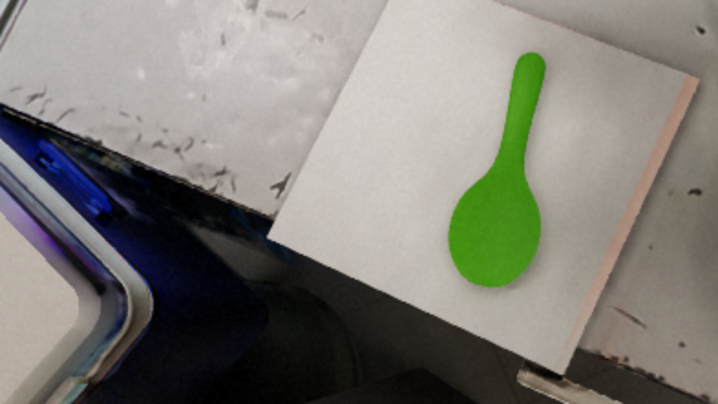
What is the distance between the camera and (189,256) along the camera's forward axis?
811 millimetres

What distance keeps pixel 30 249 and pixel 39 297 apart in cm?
3.8

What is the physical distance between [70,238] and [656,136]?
0.483 m

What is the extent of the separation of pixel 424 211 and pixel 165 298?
23.2 centimetres

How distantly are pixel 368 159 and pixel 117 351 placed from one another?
255 mm

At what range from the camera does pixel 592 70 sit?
587 millimetres

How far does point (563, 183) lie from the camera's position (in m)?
0.577

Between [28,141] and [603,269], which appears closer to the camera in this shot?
[603,269]

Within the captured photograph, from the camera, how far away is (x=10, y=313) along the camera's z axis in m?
0.561

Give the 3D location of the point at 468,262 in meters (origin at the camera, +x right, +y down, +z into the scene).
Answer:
(0.093, 0.050, 0.579)

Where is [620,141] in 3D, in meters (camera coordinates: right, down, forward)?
(0.221, -0.051, 0.571)

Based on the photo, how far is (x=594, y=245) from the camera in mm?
561

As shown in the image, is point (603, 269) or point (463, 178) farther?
point (463, 178)

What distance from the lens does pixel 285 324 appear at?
3.744 ft

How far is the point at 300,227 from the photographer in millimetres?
626

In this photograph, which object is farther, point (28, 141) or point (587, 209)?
point (28, 141)

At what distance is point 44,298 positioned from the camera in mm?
557
